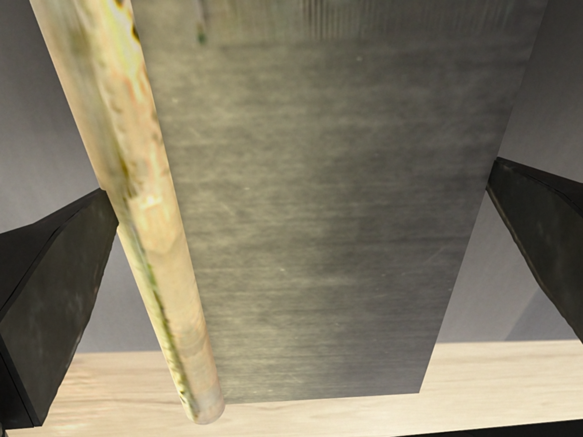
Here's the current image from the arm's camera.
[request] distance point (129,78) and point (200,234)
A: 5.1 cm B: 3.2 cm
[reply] A
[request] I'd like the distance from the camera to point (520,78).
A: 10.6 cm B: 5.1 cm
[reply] A
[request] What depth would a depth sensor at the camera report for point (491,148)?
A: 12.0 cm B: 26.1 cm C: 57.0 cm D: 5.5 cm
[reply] A
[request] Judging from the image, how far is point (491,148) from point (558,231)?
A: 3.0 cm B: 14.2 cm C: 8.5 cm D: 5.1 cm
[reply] A
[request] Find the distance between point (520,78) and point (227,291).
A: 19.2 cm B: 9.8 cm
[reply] B
